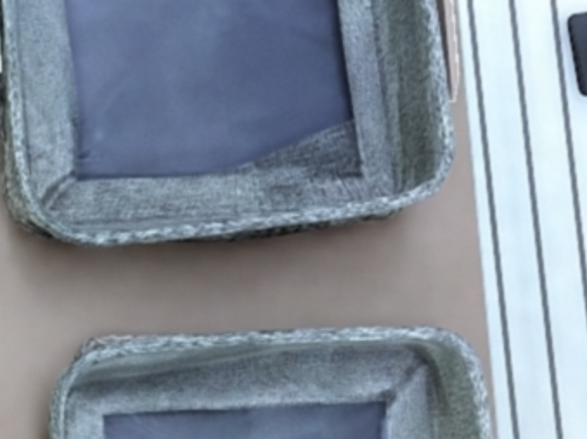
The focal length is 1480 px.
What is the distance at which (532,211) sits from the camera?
1.047m

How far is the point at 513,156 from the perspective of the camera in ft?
3.439

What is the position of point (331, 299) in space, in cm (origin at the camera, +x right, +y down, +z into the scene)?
(2.1, 4.6, 85.5)

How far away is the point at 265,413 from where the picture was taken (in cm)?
83.4

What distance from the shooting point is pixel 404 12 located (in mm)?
812

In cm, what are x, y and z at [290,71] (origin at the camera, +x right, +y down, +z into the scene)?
(-0.2, -8.6, 86.1)

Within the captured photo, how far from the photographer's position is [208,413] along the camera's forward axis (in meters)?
0.826

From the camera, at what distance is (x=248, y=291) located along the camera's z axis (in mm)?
844

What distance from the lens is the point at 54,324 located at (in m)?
0.815

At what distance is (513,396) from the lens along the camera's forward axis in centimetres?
102.8
